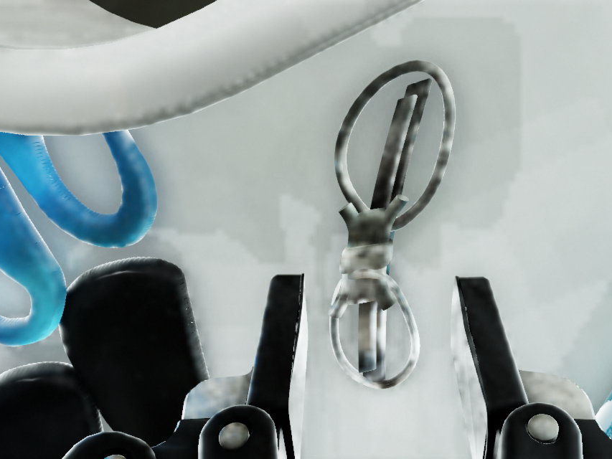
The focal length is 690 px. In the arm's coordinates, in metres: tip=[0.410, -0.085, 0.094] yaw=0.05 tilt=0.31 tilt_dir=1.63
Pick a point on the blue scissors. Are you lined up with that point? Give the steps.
Blue scissors: at (82, 226)
Where the gripper would land: (378, 301)
Error right in the picture: about -0.070 m
Error up in the picture: about 0.015 m
Picture right, in the arm's axes = (cos(yaw), sin(yaw)) = (cos(0.05), sin(0.05)) = (0.999, 0.050)
Picture up, in the arm's axes = (-sin(yaw), cos(yaw)) = (-0.050, 0.999)
Move = error right * picture right + error up * picture up = -0.070 * (0.999, 0.050) + 0.015 * (-0.050, 0.999) = (-0.071, 0.011) m
Target = tip + move = (0.410, -0.085) + (-0.071, 0.011) = (0.339, -0.074) m
Length of the move = sqrt((-0.071)^2 + 0.011^2) = 0.072 m
Lined up (within 0.02 m)? 0.072 >= 0.02, so no
